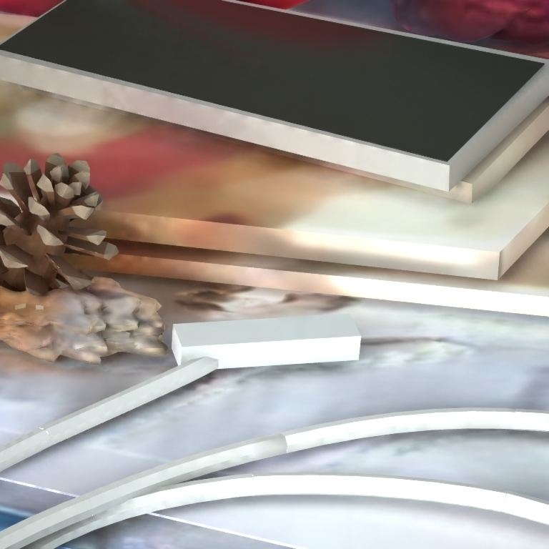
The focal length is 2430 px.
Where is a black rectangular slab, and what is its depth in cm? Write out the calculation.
Pixel: (334, 89)
Edge pixels: (12, 33), (514, 128)
Size in pixels = sqrt((514 - 12)^2 + (128 - 33)^2) = 511 px
Physical size: about 15.4 cm
Distance from the camera = focal length * physical size / size in pixels = 2430 * 15.4 / 511 = 73.2 cm
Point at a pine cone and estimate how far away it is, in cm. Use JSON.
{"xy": [21, 239], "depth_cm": 61.5}
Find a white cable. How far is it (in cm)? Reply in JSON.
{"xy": [88, 511], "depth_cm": 52.9}
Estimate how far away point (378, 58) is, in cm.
69.9
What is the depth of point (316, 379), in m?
0.60
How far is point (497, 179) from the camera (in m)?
0.67
